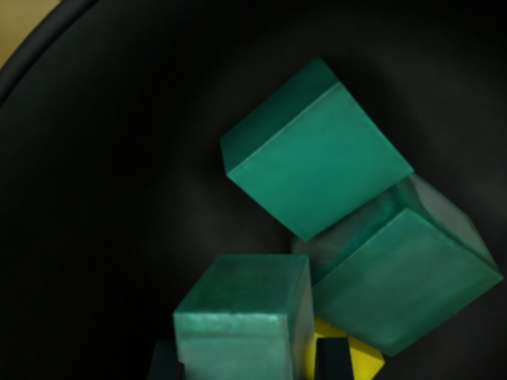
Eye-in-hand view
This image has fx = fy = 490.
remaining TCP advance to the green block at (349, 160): 29 mm.
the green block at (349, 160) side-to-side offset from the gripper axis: Right by 22 mm.
